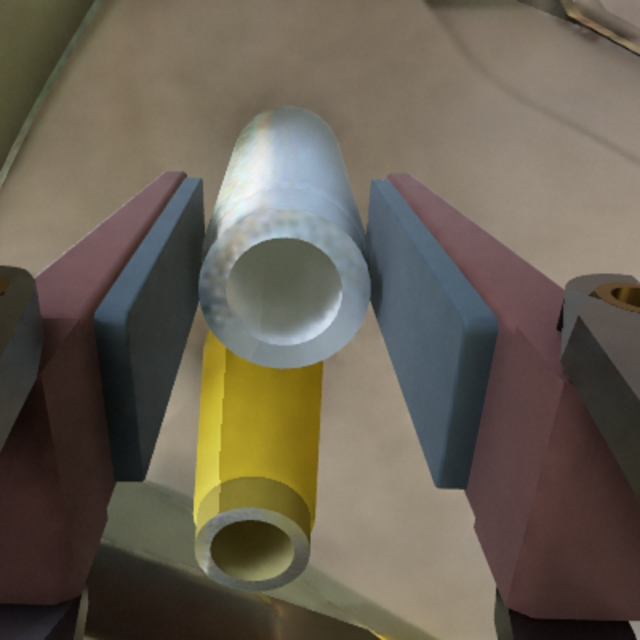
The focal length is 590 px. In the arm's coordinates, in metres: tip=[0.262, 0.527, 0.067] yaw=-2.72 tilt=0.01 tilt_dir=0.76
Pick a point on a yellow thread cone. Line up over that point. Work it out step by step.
Yellow thread cone: pixel (253, 445)
Going straight down, the gripper lands at: (285, 132)
Error right in the picture: about -0.008 m
Error up in the picture: about -0.076 m
Picture right, in the arm's axes = (cos(yaw), sin(yaw)) = (cos(-2.72), sin(-2.72)) = (-0.912, -0.409)
Picture up, in the arm's axes = (-sin(yaw), cos(yaw)) = (0.409, -0.912)
Move = error right * picture right + error up * picture up = -0.008 * (-0.912, -0.409) + (-0.076) * (0.409, -0.912) = (-0.024, 0.073) m
Target = tip + move = (0.262, 0.527) + (-0.024, 0.073) = (0.238, 0.600) m
Length of the move = sqrt((-0.024)^2 + 0.073^2) = 0.077 m
Lined up already (within 0.02 m)? 0.077 >= 0.02, so no
